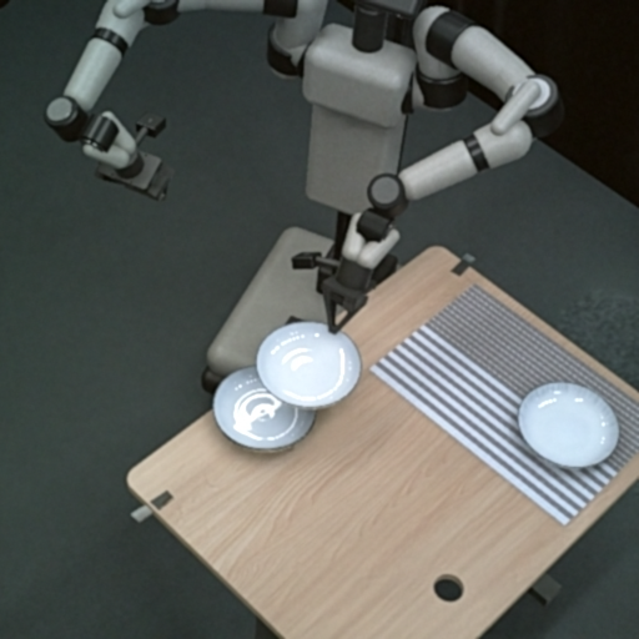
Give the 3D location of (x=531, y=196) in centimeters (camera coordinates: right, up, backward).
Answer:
(59.2, 34.4, -356.2)

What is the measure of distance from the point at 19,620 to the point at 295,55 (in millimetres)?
1300

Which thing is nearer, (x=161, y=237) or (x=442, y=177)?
(x=442, y=177)

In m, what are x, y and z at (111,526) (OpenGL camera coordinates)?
(-0.461, -0.458, -2.820)

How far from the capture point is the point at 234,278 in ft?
10.817

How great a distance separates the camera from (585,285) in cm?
336.7

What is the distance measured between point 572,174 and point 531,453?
160.1 cm

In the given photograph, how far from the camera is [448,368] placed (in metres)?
2.315

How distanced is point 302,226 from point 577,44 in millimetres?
859

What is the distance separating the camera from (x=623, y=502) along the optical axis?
2.950 metres

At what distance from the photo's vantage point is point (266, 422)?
7.220 feet

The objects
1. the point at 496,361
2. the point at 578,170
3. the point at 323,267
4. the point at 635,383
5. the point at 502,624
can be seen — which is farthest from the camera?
the point at 578,170

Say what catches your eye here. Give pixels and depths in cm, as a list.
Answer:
- white bowl (580, 424): 224.7 cm

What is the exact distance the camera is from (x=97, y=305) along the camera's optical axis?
10.537ft

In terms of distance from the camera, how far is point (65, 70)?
376.1cm

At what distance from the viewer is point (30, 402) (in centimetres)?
301.2

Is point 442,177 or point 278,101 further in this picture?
point 278,101

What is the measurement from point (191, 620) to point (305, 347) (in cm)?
80.2
